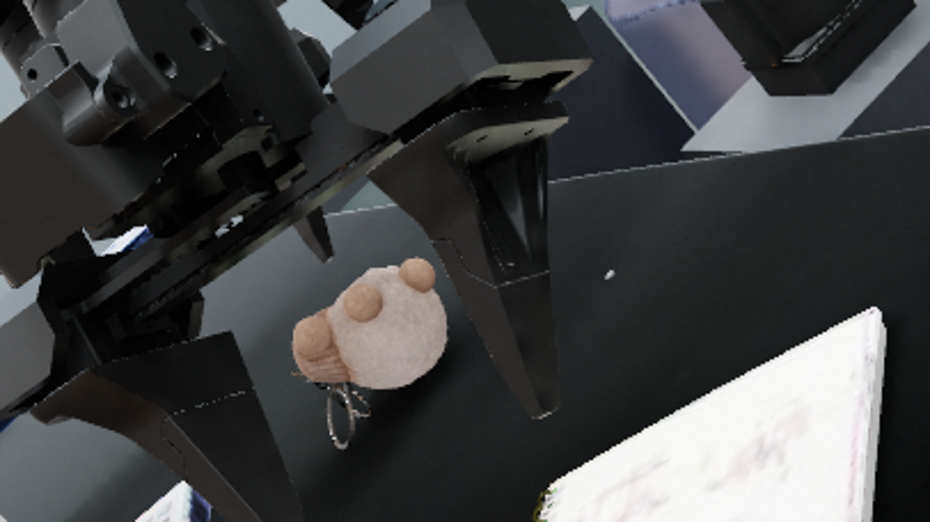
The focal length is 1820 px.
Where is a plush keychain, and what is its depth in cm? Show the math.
Position in the image: (395, 351)
Edge pixels: (334, 303), (409, 382)
Span in the image = √((409 − 334)² + (382 − 303)²) = 109 px
True span ≈ 5.2 cm
Depth = focal length × true span / span in the image = 1820 × 5.2 / 109 = 86.8 cm
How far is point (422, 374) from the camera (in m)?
0.88
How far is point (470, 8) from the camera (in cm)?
42.0
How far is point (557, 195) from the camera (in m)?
0.96
